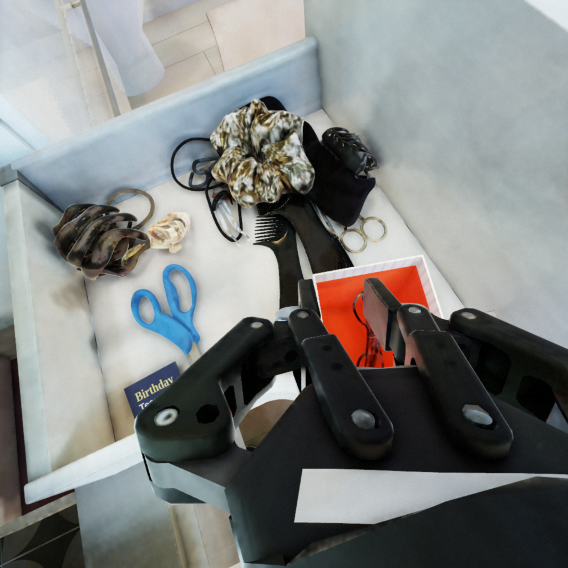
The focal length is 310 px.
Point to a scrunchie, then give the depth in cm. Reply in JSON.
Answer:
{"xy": [275, 144], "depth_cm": 28.6}

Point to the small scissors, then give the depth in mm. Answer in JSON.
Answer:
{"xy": [364, 220], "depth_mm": 312}

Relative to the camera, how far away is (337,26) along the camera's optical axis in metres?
0.273

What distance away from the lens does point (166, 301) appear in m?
0.313

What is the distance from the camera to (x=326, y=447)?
0.227 ft

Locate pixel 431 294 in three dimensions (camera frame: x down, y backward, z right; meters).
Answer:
(0.007, -0.194, 0.092)

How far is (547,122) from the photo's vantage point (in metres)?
0.144

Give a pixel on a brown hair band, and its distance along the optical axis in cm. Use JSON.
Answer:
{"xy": [152, 205], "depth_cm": 35.1}

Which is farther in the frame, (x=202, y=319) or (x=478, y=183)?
(x=202, y=319)

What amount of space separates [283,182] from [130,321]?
203 mm

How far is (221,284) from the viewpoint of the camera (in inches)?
12.27

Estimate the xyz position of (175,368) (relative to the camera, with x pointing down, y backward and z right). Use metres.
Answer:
(0.074, -0.275, -0.095)

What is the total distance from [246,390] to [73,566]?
0.916 m

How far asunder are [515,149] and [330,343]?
15.7 cm

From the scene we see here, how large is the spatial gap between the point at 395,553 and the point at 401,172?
0.951 feet

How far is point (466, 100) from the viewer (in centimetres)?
18.1

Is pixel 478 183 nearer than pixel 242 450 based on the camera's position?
No

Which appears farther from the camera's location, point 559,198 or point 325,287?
point 325,287

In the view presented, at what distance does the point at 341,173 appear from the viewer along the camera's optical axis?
302 millimetres

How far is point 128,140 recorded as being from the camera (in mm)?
323

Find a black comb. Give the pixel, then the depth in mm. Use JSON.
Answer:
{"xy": [321, 259], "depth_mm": 297}
